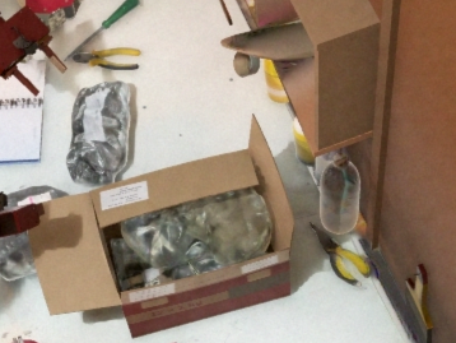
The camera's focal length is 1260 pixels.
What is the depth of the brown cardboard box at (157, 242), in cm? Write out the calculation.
Actual size ~ 52.1 cm
Endpoints: (39, 282), (289, 198)
Apparent size = sqrt((289 - 39)**2 + (282 - 198)**2) = 264 px
Distance from the camera = focal length * actual size / apparent size = 1260 * 52.1 / 264 = 248.7 cm
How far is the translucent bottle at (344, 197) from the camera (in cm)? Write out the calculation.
Actual size ~ 7.9 cm
Endpoints: (320, 197), (358, 197)
Apparent size = 358 - 320 = 38 px
Distance from the camera = focal length * actual size / apparent size = 1260 * 7.9 / 38 = 261.9 cm
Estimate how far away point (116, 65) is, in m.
2.950
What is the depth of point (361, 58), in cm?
215.5
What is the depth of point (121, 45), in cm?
299.5
